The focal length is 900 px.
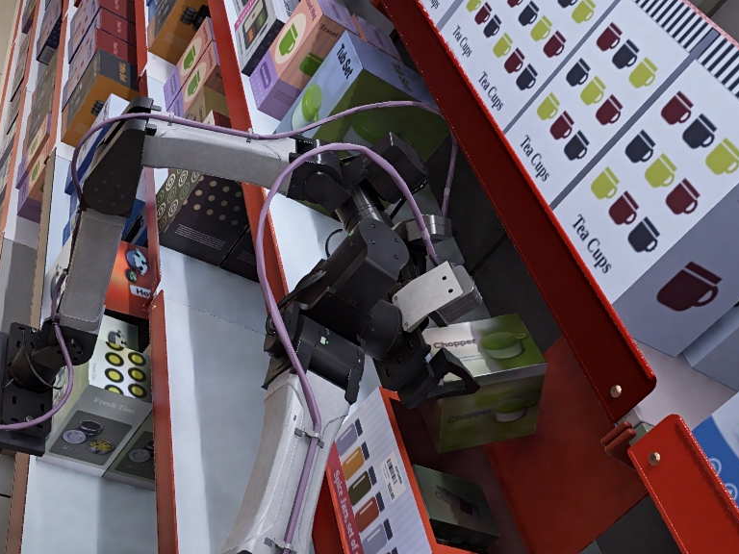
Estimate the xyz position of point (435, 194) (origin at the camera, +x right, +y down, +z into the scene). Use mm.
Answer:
(145, -181, 1979)

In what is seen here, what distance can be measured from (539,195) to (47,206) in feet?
5.251

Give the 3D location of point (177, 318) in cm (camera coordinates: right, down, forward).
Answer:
(-35.3, 7.7, 163.8)

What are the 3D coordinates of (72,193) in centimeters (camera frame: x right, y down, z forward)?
(-76.6, -21.5, 228.7)

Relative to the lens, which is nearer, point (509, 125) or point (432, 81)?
point (509, 125)

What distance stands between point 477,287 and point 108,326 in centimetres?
73.1

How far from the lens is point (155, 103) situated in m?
2.218

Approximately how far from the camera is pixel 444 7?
1249mm

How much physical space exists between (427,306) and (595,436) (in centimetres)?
25.1

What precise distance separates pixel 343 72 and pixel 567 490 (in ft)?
2.547

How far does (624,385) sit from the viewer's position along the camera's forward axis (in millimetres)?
737

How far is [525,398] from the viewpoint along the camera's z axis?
955 mm

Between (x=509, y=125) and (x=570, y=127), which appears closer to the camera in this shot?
(x=570, y=127)

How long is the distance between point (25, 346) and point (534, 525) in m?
0.718

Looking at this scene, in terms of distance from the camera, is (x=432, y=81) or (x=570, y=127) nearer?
(x=570, y=127)

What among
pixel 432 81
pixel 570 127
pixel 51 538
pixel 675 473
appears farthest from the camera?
pixel 51 538

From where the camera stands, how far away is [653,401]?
0.762m

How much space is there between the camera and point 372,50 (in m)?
1.504

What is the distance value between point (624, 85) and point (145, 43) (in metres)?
1.777

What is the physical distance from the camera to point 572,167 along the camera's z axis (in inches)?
35.67

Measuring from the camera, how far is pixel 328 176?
108.7 cm

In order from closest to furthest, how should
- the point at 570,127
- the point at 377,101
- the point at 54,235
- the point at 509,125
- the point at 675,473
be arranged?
1. the point at 675,473
2. the point at 570,127
3. the point at 509,125
4. the point at 377,101
5. the point at 54,235

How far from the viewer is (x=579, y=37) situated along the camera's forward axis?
0.973 metres
